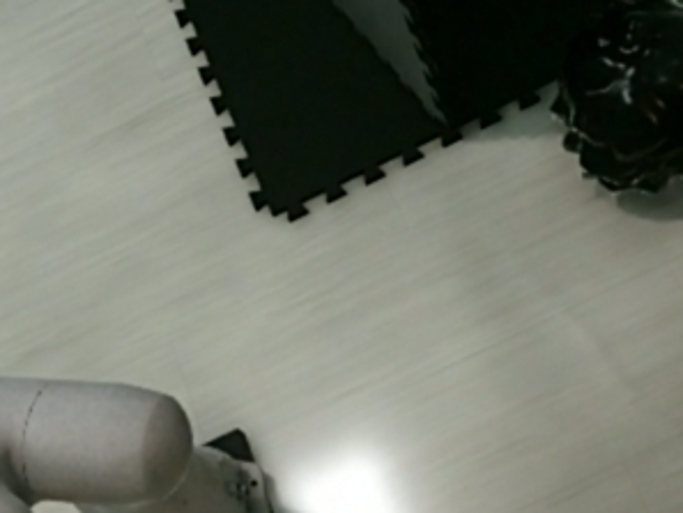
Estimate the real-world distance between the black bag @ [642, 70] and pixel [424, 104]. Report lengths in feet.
1.1 ft.
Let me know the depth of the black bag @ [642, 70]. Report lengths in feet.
3.8 ft.
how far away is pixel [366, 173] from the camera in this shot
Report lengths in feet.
4.7 ft.
